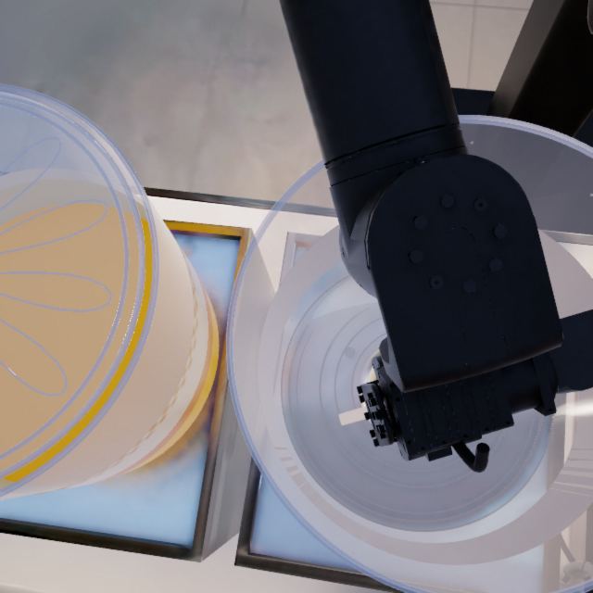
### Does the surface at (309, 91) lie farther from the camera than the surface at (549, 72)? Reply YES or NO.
NO

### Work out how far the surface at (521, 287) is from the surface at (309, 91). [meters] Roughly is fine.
0.15 m

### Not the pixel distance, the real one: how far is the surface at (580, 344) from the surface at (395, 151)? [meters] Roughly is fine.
0.20 m

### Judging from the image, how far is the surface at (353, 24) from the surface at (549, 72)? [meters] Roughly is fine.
0.96 m

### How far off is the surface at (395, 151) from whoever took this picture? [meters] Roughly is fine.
0.30 m

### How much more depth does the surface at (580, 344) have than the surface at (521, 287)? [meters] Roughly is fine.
0.13 m

